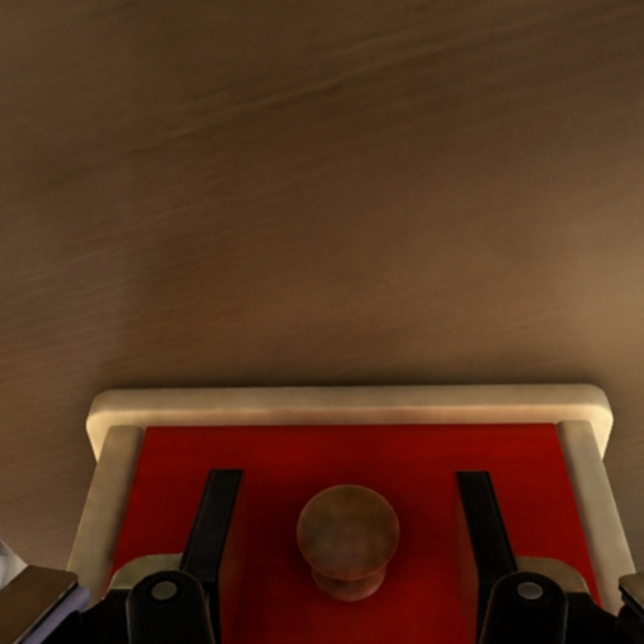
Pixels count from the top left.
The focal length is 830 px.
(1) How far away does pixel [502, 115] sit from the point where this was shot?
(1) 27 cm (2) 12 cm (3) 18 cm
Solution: 3
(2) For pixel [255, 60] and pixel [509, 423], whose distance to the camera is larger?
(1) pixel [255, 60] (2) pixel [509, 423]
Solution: 2
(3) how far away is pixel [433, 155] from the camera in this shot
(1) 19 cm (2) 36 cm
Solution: 1
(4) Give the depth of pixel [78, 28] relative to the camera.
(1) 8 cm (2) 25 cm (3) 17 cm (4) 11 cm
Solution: 3
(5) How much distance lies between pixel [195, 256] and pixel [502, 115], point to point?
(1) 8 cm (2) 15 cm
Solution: 1
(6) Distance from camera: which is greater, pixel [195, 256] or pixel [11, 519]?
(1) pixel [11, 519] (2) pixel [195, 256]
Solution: 1
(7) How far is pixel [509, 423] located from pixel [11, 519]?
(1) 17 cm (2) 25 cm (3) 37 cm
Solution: 1
